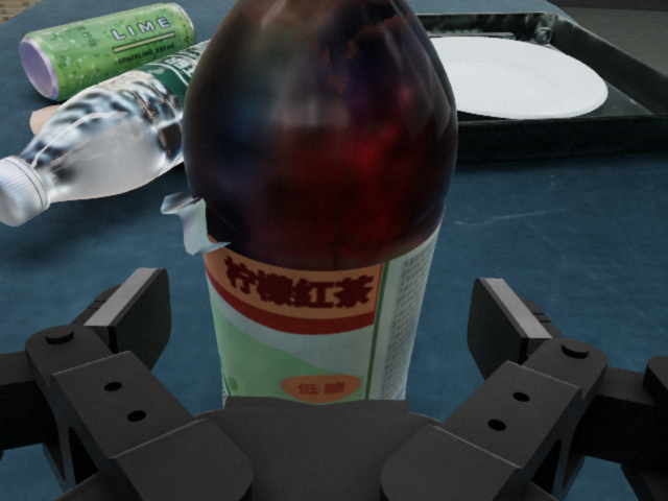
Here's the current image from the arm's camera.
the point at x=556, y=173 vs the water bottle seen at x=118, y=151 farther ... the point at x=556, y=173
the point at x=368, y=237/the point at x=645, y=334 farther from lens ... the point at x=645, y=334
depth order the point at x=57, y=324 vs the point at x=293, y=377 - farther ... the point at x=57, y=324
Euclidean distance the point at x=368, y=237 to the water bottle seen at x=118, y=151 ... 23.1 cm
more distant of the point at x=144, y=152 / the point at x=255, y=347 ... the point at x=144, y=152
estimated 3D distance, the point at x=556, y=173 to the point at x=645, y=334 ... 15.7 cm
the point at x=255, y=347 to the point at x=57, y=324 dist ... 16.3 cm
